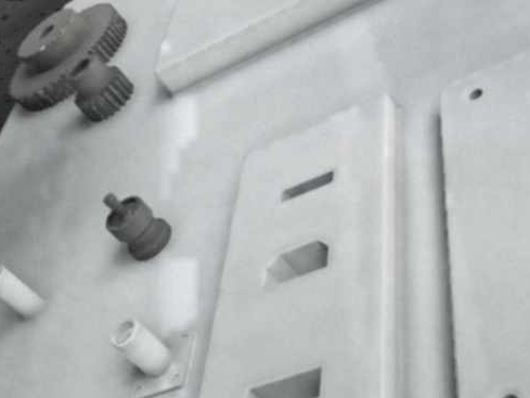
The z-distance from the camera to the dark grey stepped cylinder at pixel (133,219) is 274 millimetres.
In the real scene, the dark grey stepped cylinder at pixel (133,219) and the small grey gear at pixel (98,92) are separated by 107 millimetres, point to point.
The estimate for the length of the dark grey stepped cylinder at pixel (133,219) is 24 millimetres.
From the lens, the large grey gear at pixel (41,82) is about 414 millimetres away.
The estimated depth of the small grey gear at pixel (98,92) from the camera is 368 millimetres.
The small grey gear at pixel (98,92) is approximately 28 millimetres in width.
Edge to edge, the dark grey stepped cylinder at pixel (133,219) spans 13 millimetres.
